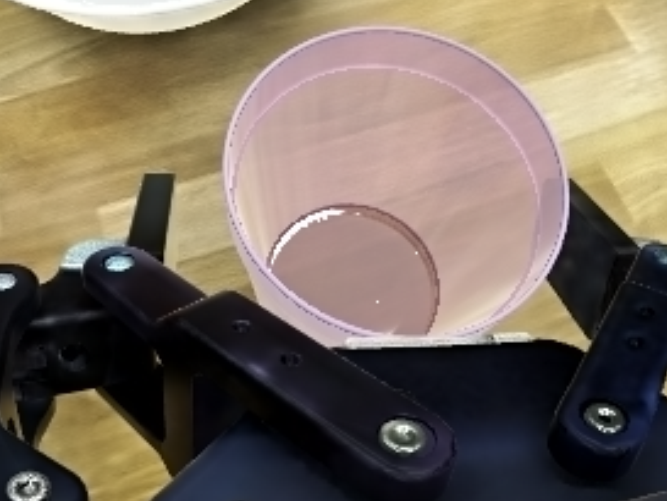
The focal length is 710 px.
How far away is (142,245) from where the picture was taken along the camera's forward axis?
0.402 feet

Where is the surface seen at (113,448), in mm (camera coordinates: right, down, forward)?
(-62, 59, 194)

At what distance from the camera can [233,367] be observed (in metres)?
0.084

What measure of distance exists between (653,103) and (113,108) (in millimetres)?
211

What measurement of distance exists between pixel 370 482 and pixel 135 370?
0.190 ft

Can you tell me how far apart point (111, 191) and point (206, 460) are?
163 millimetres

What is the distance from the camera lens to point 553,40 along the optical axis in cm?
27.3

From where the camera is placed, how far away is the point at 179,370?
93 millimetres

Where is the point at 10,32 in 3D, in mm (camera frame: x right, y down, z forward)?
(-124, -84, 245)

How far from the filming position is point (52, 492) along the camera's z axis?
2.67 inches

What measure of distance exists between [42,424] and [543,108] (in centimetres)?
21.4

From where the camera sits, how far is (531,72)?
26.5 centimetres

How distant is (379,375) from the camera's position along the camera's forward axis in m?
0.096

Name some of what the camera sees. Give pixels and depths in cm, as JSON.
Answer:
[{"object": "purple cup", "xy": [355, 191], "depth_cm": 21.9}]

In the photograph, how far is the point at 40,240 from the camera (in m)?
0.215
